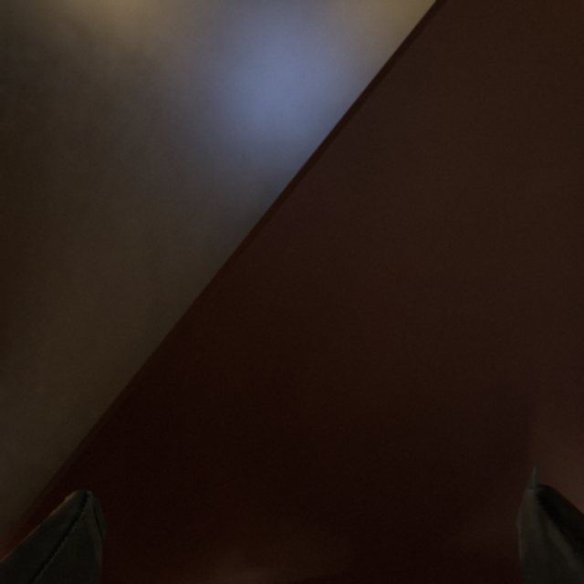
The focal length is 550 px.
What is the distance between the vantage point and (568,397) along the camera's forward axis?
173 millimetres

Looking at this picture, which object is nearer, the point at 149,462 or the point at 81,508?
the point at 81,508

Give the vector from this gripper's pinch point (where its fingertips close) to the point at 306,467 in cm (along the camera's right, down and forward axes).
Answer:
(0.2, 1.9, 8.5)

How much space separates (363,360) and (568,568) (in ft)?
0.346

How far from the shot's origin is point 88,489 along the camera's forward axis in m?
0.198

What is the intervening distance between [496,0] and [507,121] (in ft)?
0.131

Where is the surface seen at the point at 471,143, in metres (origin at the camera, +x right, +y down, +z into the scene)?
(0.058, -0.048, 0.180)

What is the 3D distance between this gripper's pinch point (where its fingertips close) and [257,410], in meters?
0.090

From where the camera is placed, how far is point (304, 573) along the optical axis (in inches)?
7.27

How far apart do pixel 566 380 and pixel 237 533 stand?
0.390 feet

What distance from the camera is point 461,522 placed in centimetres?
17.7

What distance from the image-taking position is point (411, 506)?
0.180 meters

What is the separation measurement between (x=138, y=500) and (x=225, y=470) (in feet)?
0.112

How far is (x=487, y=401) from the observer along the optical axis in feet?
0.579

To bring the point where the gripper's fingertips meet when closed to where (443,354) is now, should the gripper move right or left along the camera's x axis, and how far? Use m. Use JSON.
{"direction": "right", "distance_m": 0.046}

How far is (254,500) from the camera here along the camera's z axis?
0.188m

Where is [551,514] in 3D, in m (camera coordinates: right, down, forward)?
(0.041, 0.035, 0.087)

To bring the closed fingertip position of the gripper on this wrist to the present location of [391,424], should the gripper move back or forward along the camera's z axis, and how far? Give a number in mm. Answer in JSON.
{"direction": "forward", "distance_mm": 81}

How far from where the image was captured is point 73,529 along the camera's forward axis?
8.8cm

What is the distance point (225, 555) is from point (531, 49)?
0.195 meters

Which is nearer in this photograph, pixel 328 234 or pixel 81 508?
pixel 81 508

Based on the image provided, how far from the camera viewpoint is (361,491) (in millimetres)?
182

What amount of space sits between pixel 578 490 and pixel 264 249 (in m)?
0.126

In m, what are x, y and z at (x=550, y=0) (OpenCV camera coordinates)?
(0.083, -0.093, 0.177)
